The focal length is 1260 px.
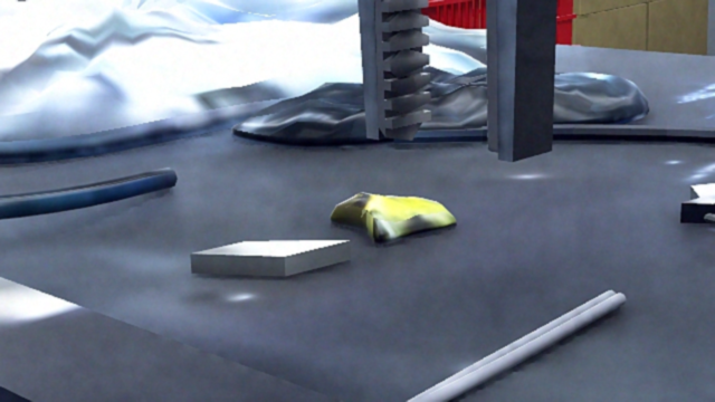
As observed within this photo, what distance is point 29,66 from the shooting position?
588 millimetres

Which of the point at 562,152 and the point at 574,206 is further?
the point at 562,152

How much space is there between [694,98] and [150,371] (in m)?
0.399

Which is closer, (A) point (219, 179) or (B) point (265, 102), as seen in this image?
(A) point (219, 179)

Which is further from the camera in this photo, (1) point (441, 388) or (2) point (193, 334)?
(2) point (193, 334)

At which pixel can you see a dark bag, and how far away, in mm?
(311, 114), 524 mm

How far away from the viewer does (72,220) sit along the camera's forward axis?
425mm

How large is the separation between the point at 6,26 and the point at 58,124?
207mm

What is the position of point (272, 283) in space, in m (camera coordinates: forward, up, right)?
(0.351, -0.023, -0.024)

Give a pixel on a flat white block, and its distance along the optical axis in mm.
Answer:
[225,262], 357 mm

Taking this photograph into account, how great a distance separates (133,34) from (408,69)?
1.319 ft

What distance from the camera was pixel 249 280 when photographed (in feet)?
1.159

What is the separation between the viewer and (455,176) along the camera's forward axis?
46.4cm

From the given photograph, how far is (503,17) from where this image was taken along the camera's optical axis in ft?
0.764

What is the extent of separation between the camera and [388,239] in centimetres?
38.1

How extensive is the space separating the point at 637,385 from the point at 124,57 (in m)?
0.379

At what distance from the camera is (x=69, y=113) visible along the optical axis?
526mm

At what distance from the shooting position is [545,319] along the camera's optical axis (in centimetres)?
31.3

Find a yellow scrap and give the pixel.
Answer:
[359, 209]

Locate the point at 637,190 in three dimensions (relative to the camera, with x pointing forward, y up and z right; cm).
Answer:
(43.4, 0.4, 9.7)

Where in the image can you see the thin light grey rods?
(615,299)
